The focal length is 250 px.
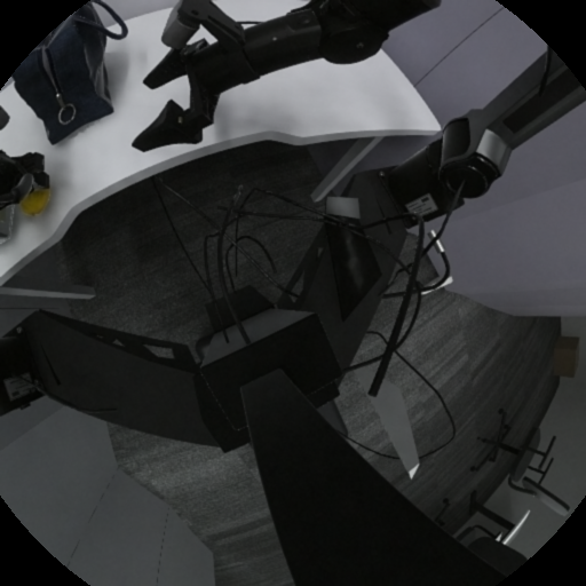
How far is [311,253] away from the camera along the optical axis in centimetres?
38.1

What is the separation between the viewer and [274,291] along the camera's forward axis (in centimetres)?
101.6

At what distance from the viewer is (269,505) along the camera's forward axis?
2.53 inches

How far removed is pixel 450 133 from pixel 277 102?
270 mm

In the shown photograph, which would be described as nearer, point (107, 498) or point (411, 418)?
point (107, 498)

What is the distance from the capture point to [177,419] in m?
0.302

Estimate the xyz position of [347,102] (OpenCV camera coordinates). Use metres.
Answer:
(0.102, -0.357, 0.355)

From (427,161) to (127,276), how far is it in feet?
3.448

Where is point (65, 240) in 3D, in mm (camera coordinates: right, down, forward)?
(-1041, -239, 764)

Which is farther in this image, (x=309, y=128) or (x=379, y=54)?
(x=379, y=54)

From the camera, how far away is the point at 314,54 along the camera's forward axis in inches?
5.73

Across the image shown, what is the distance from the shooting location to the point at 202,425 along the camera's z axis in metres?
0.326

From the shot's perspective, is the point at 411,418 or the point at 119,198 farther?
the point at 411,418

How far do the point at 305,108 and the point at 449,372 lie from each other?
1.589 meters

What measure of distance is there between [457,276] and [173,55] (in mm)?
1385

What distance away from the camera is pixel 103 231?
2.702 feet

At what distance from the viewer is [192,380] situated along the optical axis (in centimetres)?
32.8
